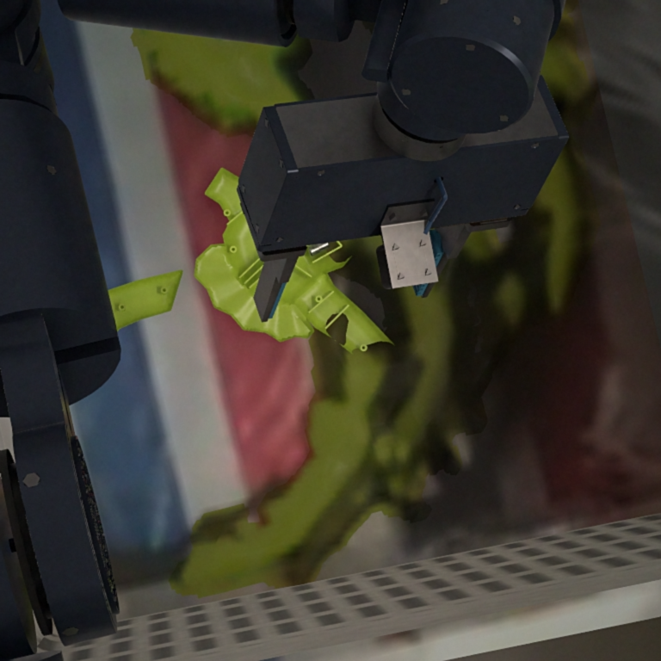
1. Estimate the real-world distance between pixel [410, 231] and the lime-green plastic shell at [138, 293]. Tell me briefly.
Close to 58.3 centimetres.
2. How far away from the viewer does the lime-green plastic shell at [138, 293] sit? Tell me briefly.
Looks like 173.5 centimetres.
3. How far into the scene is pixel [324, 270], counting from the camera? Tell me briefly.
About 174.2 centimetres from the camera.
